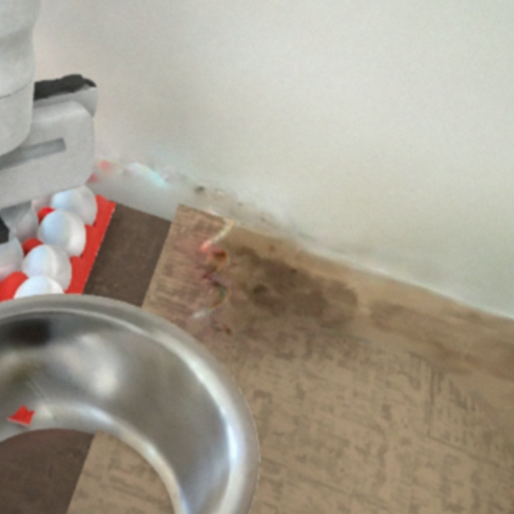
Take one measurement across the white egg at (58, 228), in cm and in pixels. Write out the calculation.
Real size ~ 4.4 cm
Edges: (43, 220), (85, 243)
Size in the image = sqrt((85 - 43)**2 + (243 - 220)**2) = 48 px
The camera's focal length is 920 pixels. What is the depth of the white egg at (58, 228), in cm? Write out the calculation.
Depth = focal length * real size / size in the image = 920 * 4.4 / 48 = 84.3 cm
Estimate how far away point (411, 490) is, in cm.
78.9
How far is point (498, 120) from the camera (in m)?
0.821
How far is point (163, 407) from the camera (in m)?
0.718
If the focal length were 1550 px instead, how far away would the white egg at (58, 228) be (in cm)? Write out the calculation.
Depth = focal length * real size / size in the image = 1550 * 4.4 / 48 = 142.1 cm
